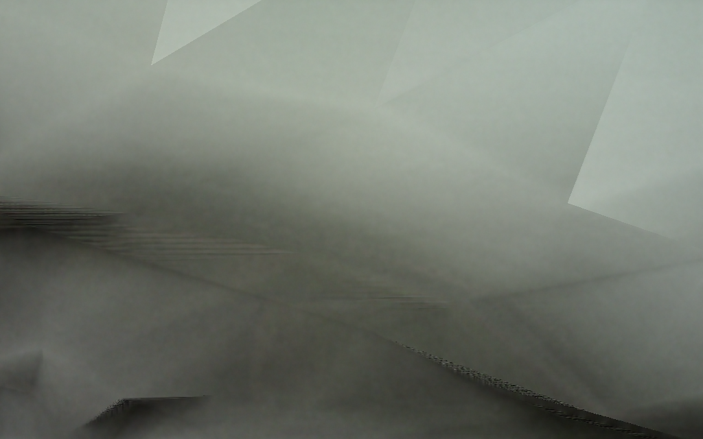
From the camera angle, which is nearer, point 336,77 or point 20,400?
point 336,77

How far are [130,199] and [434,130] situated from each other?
0.011 m

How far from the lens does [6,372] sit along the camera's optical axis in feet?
0.140

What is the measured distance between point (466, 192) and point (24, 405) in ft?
0.108

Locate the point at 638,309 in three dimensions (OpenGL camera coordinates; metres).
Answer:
(0.011, -0.004, -0.031)

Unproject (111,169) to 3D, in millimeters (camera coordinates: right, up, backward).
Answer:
(-9, 2, -29)

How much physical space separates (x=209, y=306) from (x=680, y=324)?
0.020 meters

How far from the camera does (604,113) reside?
0.094 ft

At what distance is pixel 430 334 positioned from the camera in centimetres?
3.5

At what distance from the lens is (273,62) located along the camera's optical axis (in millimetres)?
27

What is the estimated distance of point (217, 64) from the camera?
0.088 ft

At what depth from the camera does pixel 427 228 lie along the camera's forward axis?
2.9 centimetres

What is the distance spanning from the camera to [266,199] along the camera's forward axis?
0.030 meters

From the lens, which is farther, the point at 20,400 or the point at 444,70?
the point at 20,400

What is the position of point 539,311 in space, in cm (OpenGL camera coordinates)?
(0.7, -0.4, -3.2)

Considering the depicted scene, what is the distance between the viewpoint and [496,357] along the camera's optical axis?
0.033m

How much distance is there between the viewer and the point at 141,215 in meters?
0.030

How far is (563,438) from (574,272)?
0.014 meters
